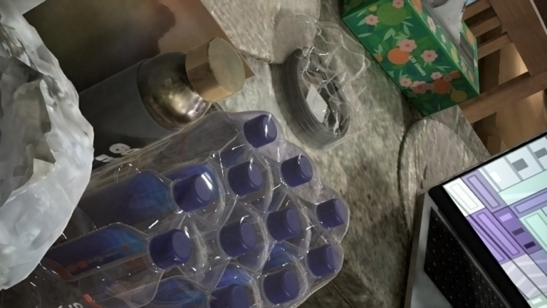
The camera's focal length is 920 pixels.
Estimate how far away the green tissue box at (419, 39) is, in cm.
129.0
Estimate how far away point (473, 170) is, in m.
1.212
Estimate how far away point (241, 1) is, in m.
1.016
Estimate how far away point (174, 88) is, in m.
0.743
